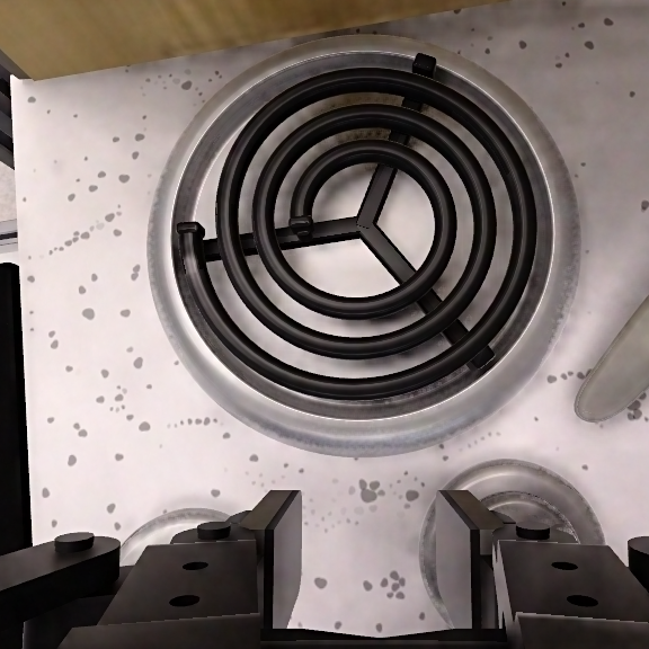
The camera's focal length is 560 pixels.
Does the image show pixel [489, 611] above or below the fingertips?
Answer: Below.
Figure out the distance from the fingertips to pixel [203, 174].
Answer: Approx. 12.4 cm.
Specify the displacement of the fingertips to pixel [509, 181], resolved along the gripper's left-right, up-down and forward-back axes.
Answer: Right by 4.1 cm, up by 9.2 cm, forward by 3.2 cm.
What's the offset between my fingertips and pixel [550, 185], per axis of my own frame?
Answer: Right by 5.5 cm, up by 9.3 cm, forward by 3.7 cm.
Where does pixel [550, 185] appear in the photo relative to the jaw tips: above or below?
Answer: Above.
